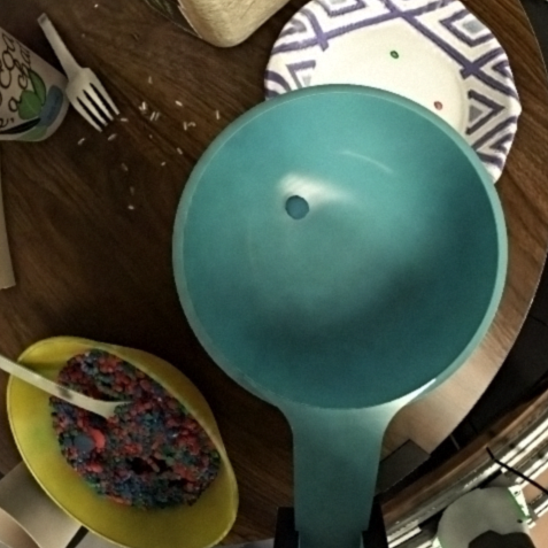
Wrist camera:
<question>Which vertical adjustment, up or down in the camera picture, aims the jaws straight at the yellow bowl near [186, 533]?</question>
<answer>down</answer>
<question>How far in front of the end effector tip, along its axis, is the white spoon near [56, 391] (inches)?</question>
<answer>roughly 3.1 inches</answer>
<question>Determine whether the colorful pebbles is within 4 inches of the end-effector fingertips. (Y/N)</question>
<answer>N</answer>
<question>How should I move, left or right, to get my gripper in line with the yellow bowl near [186, 533]?</question>
<answer>left</answer>
<question>How far to go forward till I'm level with the yellow bowl near [186, 533] (inches)?</question>
<answer>roughly 2.9 inches</answer>
